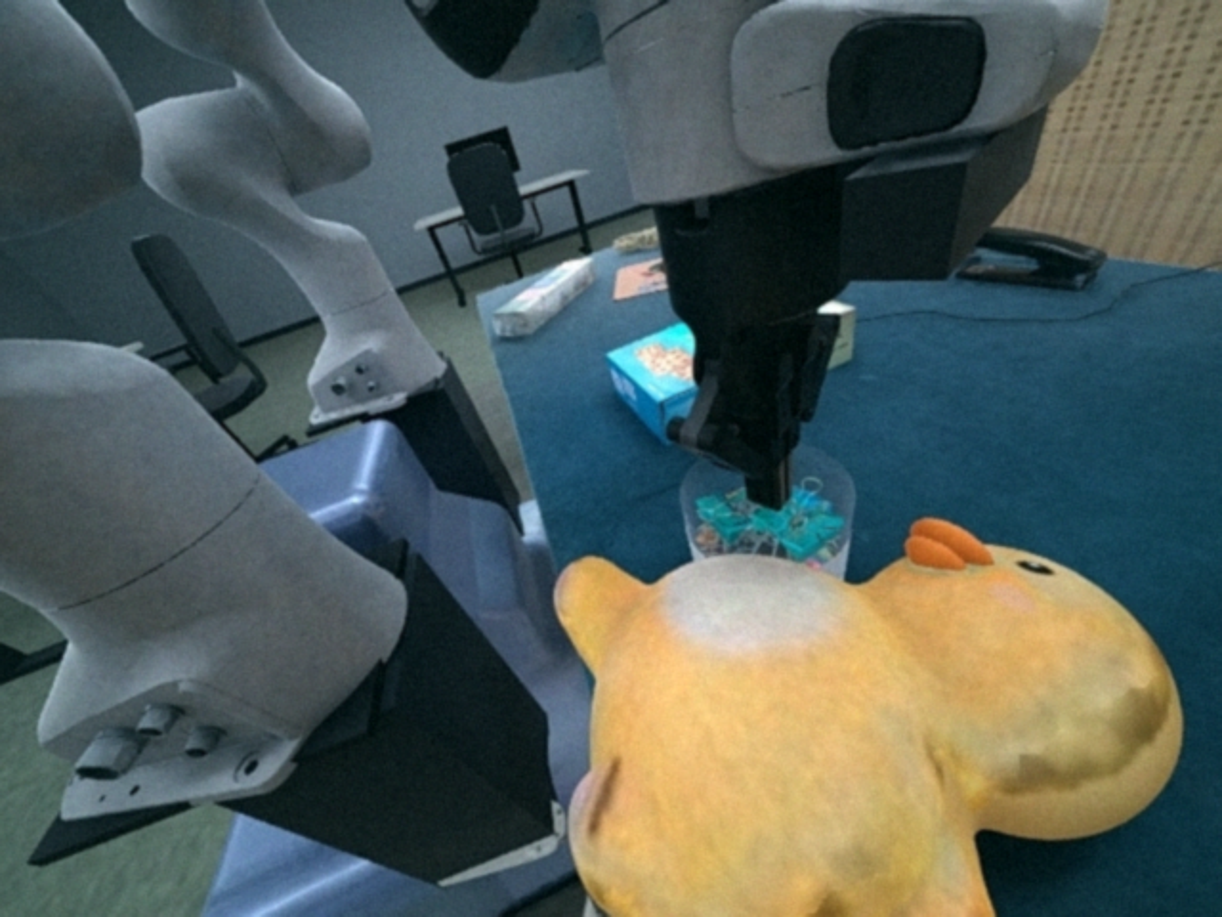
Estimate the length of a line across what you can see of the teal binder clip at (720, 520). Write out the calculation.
Physical size ≈ 3.5 cm
Endpoints: (697, 499), (738, 536)
Apparent size = √((738 - 697)² + (536 - 499)²) = 55 px
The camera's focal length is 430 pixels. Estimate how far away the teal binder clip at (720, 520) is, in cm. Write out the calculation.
Depth = focal length × physical size / apparent size = 430 × 3.5 / 55 = 27.4 cm
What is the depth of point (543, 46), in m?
0.165
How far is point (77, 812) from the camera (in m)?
0.264
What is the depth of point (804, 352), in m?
0.199
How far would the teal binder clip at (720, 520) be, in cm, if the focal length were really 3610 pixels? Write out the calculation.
Depth = focal length × physical size / apparent size = 3610 × 3.5 / 55 = 229.7 cm
